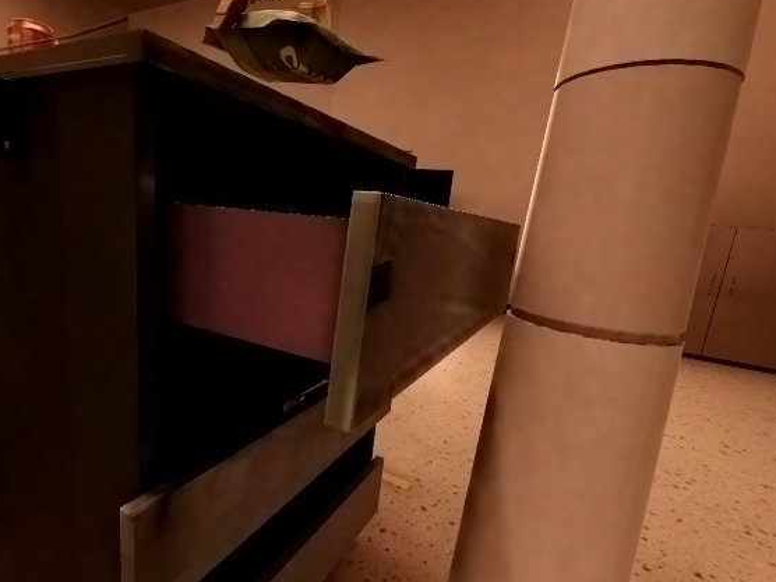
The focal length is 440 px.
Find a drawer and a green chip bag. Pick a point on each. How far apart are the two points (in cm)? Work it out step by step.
Drawer: at (394, 267), depth ~ 30.0 cm
Green chip bag: at (279, 42), depth ~ 49.7 cm
Difference across the image ~ 29.1 cm
Depth difference = 49.7 - 30.0 = 19.7 cm
Distance = sqrt(difference across the image**2 + depth difference**2) = sqrt(29.1**2 + 19.7**2) = 35.1 cm
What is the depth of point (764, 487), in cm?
145.4
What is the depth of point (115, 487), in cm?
45.2
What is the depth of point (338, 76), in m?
0.524
